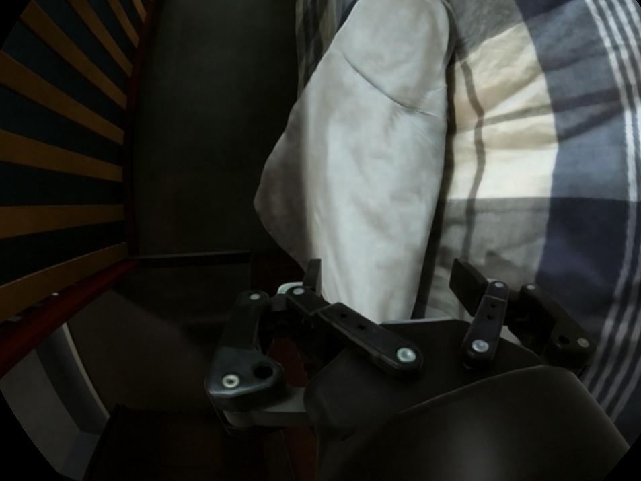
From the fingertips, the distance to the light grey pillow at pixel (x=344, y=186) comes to 12 centimeters.
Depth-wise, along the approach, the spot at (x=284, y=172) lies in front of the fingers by 25 centimeters.
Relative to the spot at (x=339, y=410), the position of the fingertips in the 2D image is higher.
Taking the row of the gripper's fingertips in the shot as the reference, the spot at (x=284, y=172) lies above it.
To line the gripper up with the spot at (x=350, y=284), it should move 2 centimeters to the left and 6 centimeters down.
